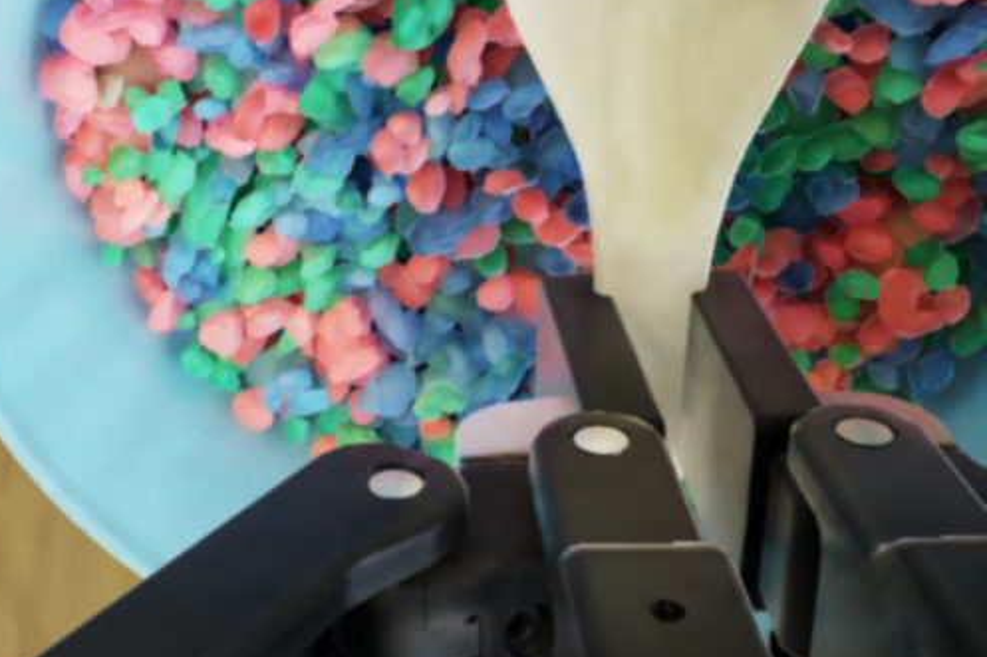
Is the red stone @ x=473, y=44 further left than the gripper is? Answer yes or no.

yes

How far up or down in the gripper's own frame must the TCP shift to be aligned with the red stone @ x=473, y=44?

up by 25 mm

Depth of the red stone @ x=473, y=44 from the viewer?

approximately 202 mm

